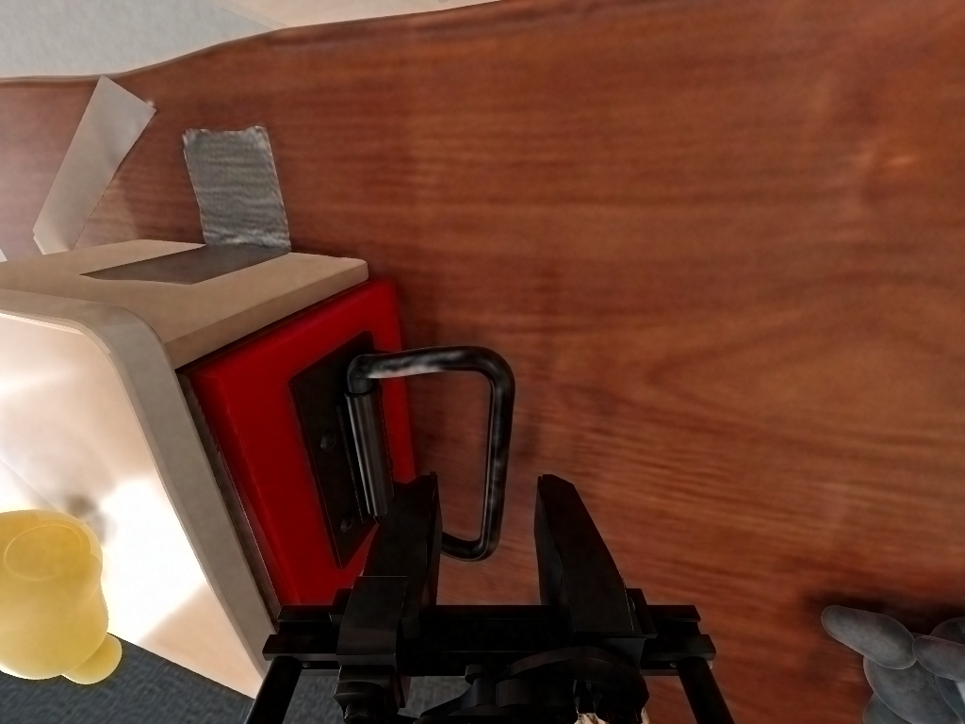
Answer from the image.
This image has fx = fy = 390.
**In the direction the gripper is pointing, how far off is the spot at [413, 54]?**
6.2 centimeters

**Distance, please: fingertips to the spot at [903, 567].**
16.8 centimeters

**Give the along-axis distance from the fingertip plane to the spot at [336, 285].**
4.7 centimeters

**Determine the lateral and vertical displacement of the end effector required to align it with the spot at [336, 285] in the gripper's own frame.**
left 5.6 centimeters / up 5.9 centimeters

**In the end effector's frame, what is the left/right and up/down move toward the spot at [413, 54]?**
left 2.4 centimeters / up 13.1 centimeters

